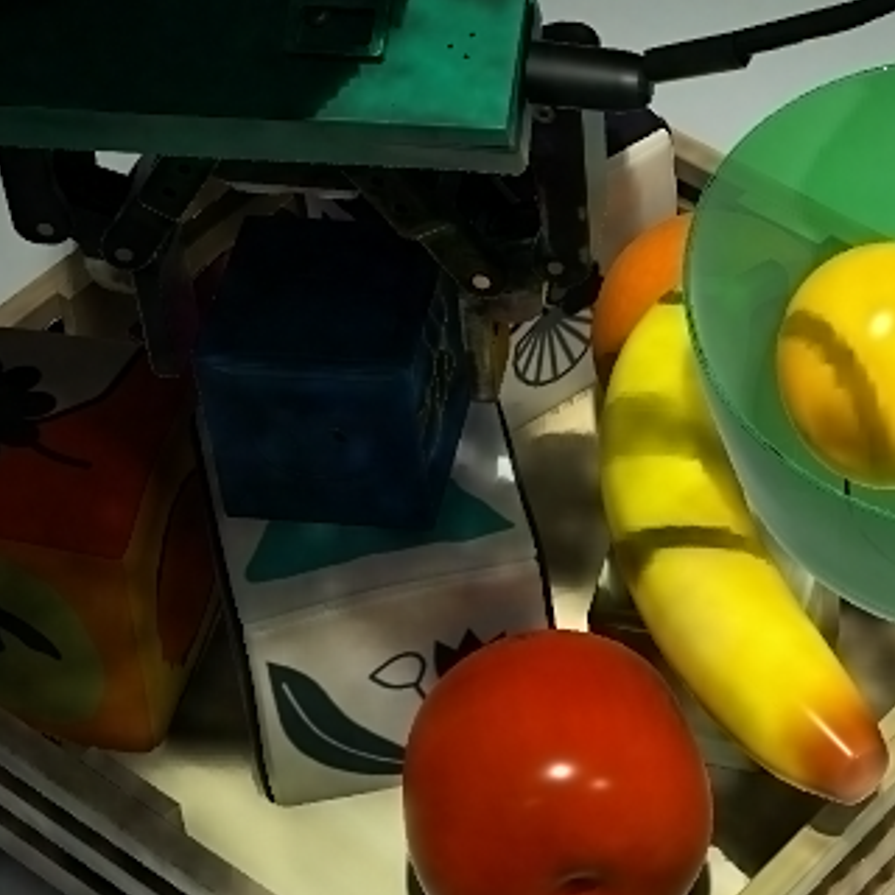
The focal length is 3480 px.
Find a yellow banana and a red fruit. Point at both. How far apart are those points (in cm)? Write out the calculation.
Yellow banana: at (818, 745), depth ≈ 81.3 cm
Red fruit: at (521, 767), depth ≈ 82.2 cm
Offset across the image ≈ 7.0 cm
Depth offset = 82.2 - 81.3 = 0.9 cm
Straight-line distance = √(offset across the image² + depth offset²) = √(7.0² + 0.9²) = 7.1 cm
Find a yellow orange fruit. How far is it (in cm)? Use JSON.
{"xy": [893, 317], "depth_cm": 85.9}
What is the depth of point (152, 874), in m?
0.858
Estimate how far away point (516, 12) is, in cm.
67.9
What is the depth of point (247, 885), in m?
0.830
